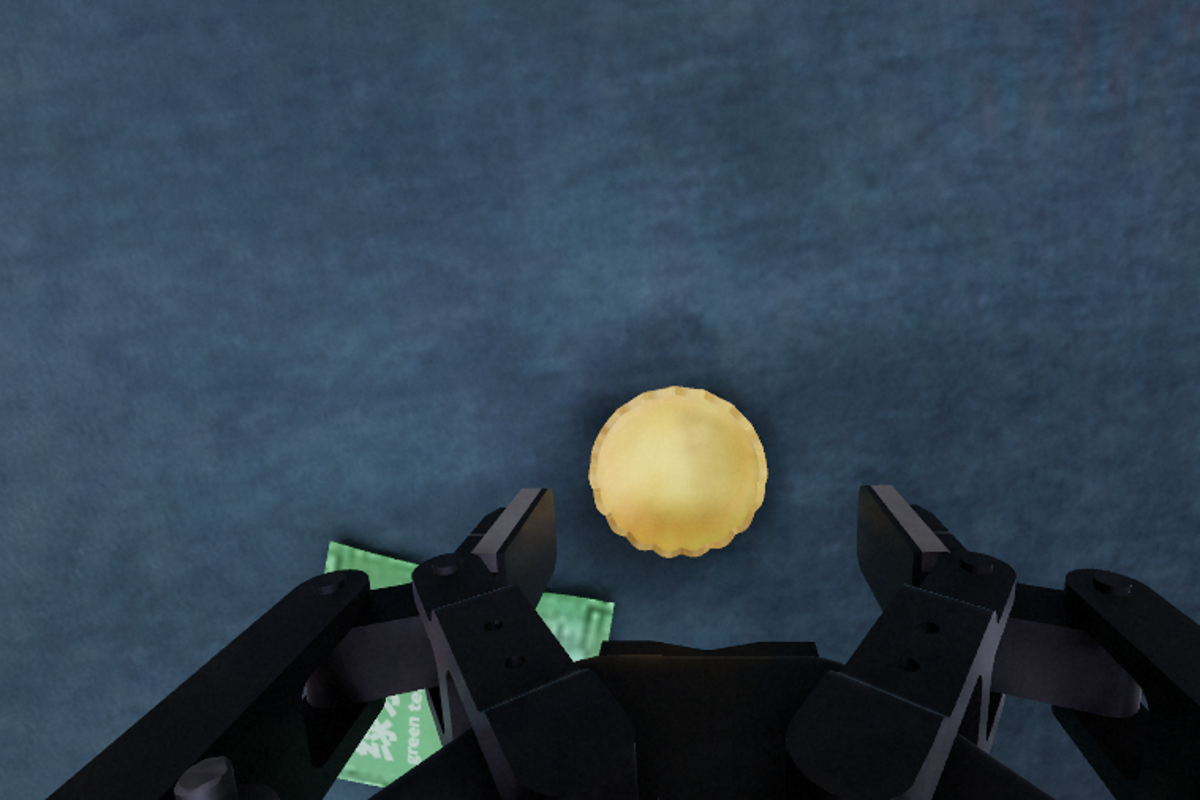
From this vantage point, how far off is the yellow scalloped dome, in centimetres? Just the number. 17.5
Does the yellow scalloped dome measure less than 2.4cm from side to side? No
